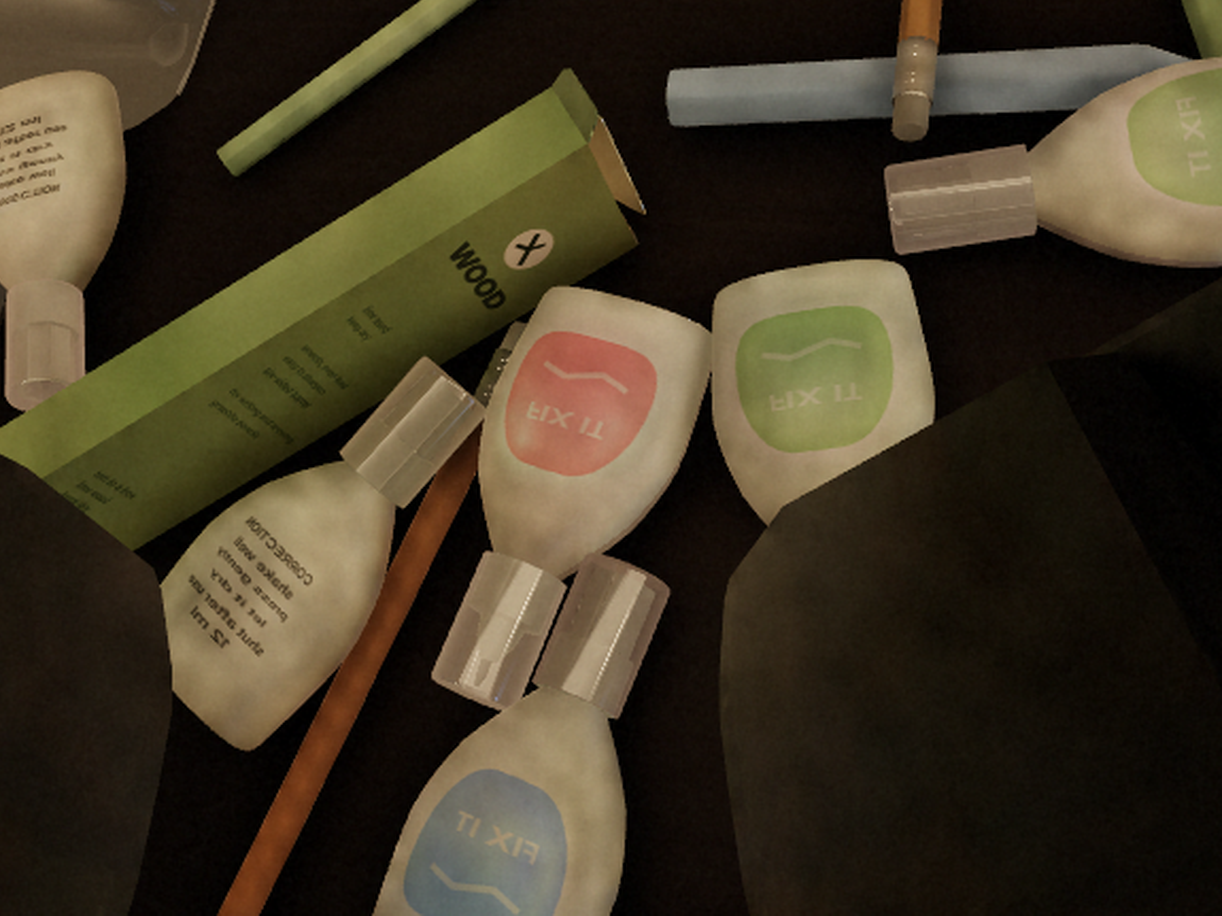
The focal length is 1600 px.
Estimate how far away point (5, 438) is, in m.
0.300
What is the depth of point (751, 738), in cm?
9.0
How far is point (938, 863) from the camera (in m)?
0.054
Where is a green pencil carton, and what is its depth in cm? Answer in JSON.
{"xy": [202, 430], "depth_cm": 30.5}
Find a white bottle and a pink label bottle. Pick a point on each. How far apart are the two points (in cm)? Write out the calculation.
White bottle: pixel (283, 551), depth: about 29.4 cm
Pink label bottle: pixel (591, 434), depth: about 28.6 cm
Difference across the image: about 6.0 cm
Depth difference = 29.4 - 28.6 = 0.8 cm
Total distance = sqrt(difference across the image^2 + depth difference^2) = sqrt(6.0^2 + 0.8^2) = 6.1 cm
